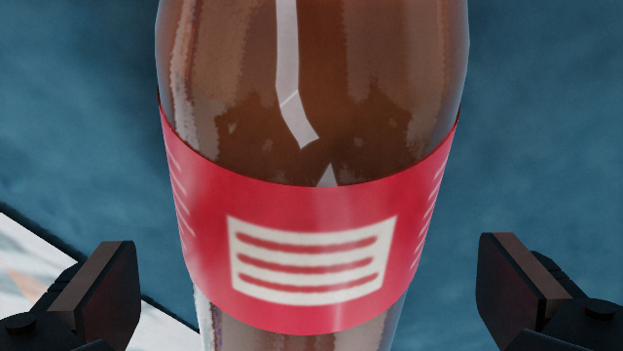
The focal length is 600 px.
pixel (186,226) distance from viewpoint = 12.4 centimeters
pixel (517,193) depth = 18.5 centimeters
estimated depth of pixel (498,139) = 17.0 centimeters
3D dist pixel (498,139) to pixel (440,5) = 8.9 centimeters
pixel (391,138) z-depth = 9.5 centimeters
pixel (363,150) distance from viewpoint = 9.5 centimeters
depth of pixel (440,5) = 8.9 centimeters
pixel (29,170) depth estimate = 17.1 centimeters
